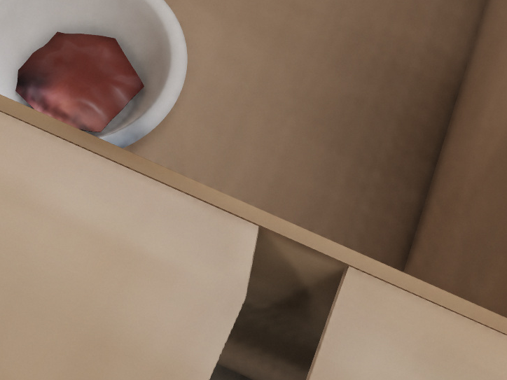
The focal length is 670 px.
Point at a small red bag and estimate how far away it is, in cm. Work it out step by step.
Location: (54, 81)
Edge pixels: (44, 45), (117, 114)
Apparent span = sqrt((117 - 44)^2 + (114 - 45)^2) = 100 px
True span: about 7.0 cm
Depth = focal length * true span / apparent span = 670 * 7.0 / 100 = 46.9 cm
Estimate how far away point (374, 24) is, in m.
0.501
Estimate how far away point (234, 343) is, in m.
0.312
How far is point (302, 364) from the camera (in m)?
0.290
